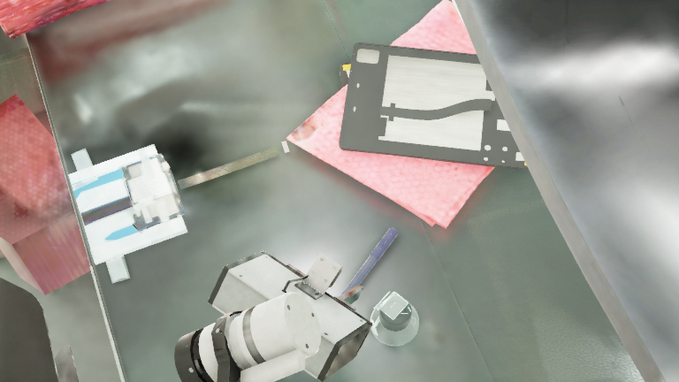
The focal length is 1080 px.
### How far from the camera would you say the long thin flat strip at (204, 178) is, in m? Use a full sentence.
The long thin flat strip at (204, 178) has a depth from the camera of 1.32 m.

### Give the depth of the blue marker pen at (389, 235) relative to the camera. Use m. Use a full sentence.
The estimated depth of the blue marker pen at (389, 235) from the camera is 1.27 m.

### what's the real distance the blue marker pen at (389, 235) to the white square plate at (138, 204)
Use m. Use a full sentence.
As the crow flies, the blue marker pen at (389, 235) to the white square plate at (138, 204) is 0.31 m.

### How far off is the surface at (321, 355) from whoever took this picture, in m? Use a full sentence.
The z-distance from the camera to the surface at (321, 355) is 1.03 m.

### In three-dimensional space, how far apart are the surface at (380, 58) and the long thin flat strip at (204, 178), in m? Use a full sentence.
distance from the surface at (380, 58) to the long thin flat strip at (204, 178) is roughly 0.27 m

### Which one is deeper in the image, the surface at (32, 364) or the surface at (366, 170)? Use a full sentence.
Checking the surface at (366, 170) against the surface at (32, 364), the farther from the camera turns out to be the surface at (32, 364).

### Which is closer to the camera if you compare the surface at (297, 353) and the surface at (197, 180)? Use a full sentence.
Between the surface at (297, 353) and the surface at (197, 180), the one more in the foreground is the surface at (297, 353).

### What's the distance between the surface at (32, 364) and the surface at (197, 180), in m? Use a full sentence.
From the surface at (32, 364) to the surface at (197, 180) it is 0.52 m.

